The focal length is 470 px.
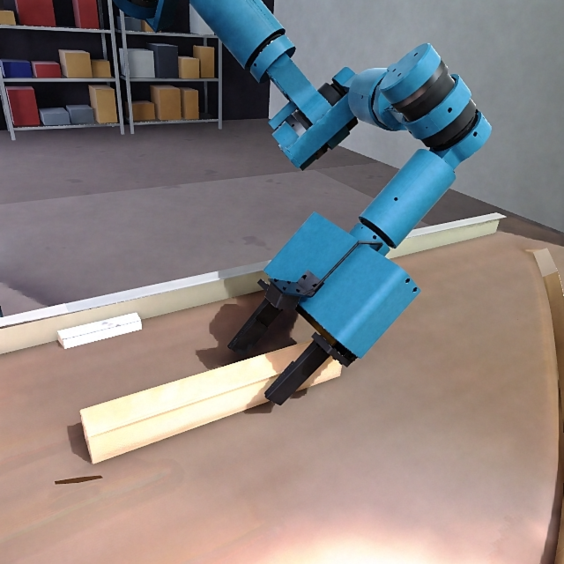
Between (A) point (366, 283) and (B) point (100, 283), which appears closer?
(A) point (366, 283)

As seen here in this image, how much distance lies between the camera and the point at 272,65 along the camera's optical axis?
68.4 cm

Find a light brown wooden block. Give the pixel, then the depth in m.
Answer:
[178,411], 0.413 m

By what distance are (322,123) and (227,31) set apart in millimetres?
191

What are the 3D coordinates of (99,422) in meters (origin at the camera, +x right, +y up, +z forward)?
(-0.151, -0.116, 0.389)

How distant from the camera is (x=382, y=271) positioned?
408 mm

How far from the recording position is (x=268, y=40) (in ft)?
2.215

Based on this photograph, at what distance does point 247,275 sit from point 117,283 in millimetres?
1759

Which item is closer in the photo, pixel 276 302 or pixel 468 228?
pixel 276 302

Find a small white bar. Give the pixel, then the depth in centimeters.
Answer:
(124,323), 54.8 centimeters

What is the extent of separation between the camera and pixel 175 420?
0.417m

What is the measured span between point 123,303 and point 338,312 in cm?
27.7

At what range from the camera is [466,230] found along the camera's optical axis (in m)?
0.855

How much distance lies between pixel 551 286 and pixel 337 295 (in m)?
0.464

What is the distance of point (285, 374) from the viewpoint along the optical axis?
1.408 feet

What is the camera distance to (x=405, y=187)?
0.440 metres

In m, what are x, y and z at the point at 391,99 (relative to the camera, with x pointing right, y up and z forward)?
(0.100, 0.167, 0.428)

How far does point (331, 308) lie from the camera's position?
420 millimetres

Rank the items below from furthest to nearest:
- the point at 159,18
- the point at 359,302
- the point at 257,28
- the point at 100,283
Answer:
1. the point at 100,283
2. the point at 159,18
3. the point at 257,28
4. the point at 359,302
